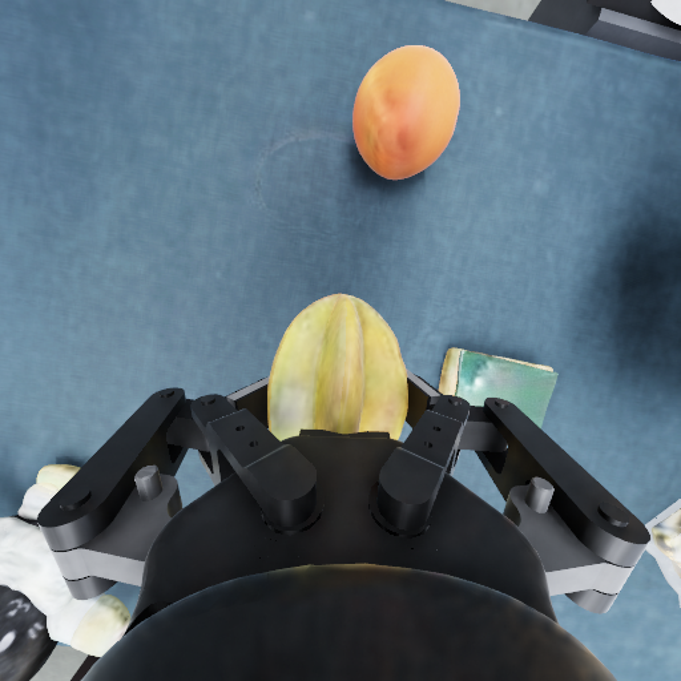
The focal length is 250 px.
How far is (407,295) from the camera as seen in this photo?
0.248 m

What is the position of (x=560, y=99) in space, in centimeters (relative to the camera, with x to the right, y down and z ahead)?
(20.4, -22.4, 23.2)

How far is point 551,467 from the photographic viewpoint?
7.2cm

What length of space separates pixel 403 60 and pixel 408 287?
0.157 meters

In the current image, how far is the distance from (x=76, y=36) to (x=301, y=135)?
0.204 m

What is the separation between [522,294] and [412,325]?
114 millimetres

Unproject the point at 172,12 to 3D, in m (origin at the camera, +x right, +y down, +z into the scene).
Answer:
(-0.144, -0.281, 0.215)

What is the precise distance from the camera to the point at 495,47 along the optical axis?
22.5 centimetres

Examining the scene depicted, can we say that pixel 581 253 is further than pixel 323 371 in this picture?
Yes

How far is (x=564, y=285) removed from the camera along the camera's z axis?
0.252 meters

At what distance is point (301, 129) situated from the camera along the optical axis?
0.749ft

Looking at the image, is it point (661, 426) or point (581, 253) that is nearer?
point (581, 253)

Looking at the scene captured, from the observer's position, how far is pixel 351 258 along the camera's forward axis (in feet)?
0.796

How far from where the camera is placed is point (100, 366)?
247 mm

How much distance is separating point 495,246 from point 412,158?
0.121 m

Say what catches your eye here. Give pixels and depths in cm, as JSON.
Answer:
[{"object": "orange fruit", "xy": [420, 104], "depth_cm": 16.3}]

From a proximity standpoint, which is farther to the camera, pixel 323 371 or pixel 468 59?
pixel 468 59

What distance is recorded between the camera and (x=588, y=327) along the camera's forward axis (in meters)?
0.258
